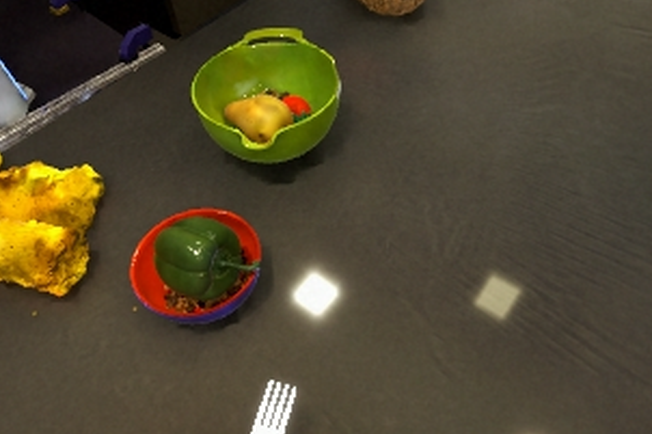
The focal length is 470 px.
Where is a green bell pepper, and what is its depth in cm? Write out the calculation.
Location: (188, 266)
Edge pixels: (164, 285), (232, 230)
Size in pixels = sqrt((232 - 164)**2 + (285 - 230)**2) = 87 px
True size ~ 8.6 cm
Depth = focal length * true size / size in pixels = 470 * 8.6 / 87 = 46.5 cm
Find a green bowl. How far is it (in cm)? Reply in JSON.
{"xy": [294, 63], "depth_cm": 65.8}
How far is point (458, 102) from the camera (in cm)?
68.5
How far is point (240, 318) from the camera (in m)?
0.511
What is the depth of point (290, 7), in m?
0.854
